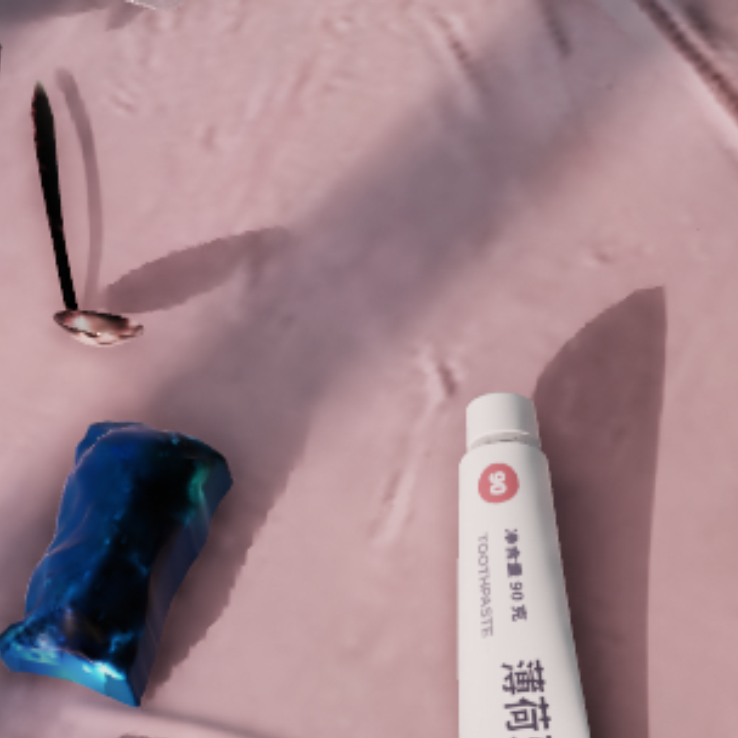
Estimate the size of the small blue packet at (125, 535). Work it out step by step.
Real size ≈ 10.3 cm
Endpoints: (66, 679), (168, 432)
Apparent size = √((168 - 66)² + (679 - 432)²) = 267 px
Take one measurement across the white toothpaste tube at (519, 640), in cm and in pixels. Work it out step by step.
Real size ≈ 4.2 cm
Endpoints: (459, 650), (572, 632)
Apparent size = √((572 - 459)² + (650 - 632)²) = 114 px
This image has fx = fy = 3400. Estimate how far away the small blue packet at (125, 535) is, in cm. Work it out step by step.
Distance = focal length × real size / apparent size = 3400 × 10.3 / 267 = 131.2 cm
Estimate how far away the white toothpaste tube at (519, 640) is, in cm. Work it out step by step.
Distance = focal length × real size / apparent size = 3400 × 4.2 / 114 = 125.3 cm
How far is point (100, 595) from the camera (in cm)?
123.6
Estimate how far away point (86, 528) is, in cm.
125.1
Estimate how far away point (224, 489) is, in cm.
129.3
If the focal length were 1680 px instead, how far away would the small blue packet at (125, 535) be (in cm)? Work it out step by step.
Distance = focal length × real size / apparent size = 1680 × 10.3 / 267 = 64.8 cm
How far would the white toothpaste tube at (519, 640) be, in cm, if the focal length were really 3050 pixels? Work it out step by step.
Distance = focal length × real size / apparent size = 3050 × 4.2 / 114 = 112.4 cm
